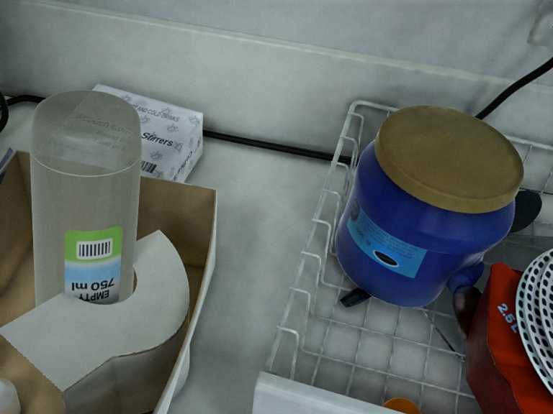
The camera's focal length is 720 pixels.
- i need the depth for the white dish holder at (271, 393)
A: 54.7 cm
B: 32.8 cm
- A
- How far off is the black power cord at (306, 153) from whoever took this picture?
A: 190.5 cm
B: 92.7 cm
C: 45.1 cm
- B
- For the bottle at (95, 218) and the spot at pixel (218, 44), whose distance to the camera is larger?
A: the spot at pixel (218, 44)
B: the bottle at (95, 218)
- A
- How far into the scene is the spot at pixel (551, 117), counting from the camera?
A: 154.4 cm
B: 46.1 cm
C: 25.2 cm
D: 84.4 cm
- D
